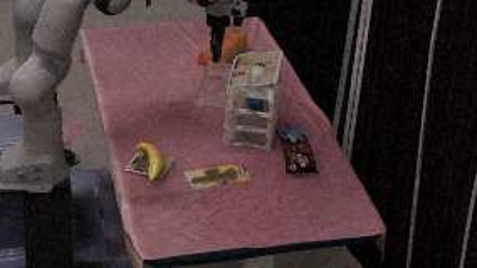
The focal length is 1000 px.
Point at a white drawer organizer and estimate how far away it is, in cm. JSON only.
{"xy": [249, 131], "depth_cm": 311.1}
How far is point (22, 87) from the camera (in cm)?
266.3
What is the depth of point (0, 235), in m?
3.151
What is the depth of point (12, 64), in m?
3.281
